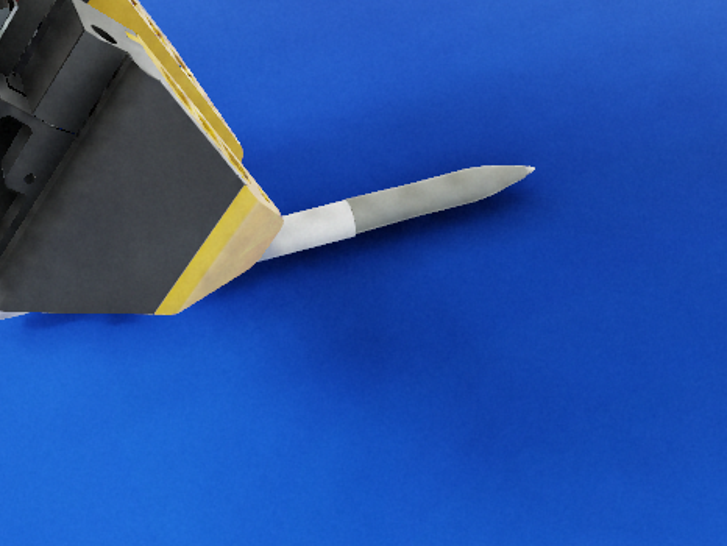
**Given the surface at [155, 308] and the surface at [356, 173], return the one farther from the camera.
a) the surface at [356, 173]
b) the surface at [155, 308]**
a) the surface at [356, 173]

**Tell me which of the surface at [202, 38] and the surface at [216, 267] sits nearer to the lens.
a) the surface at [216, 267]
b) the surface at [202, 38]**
a) the surface at [216, 267]

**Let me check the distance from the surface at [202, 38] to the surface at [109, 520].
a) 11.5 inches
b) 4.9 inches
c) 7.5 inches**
c) 7.5 inches

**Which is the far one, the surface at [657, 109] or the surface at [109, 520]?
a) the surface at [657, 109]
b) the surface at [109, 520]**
a) the surface at [657, 109]

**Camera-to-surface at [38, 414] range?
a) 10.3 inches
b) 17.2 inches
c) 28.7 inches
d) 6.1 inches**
a) 10.3 inches

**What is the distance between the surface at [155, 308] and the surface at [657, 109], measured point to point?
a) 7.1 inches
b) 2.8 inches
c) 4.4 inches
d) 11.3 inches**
a) 7.1 inches

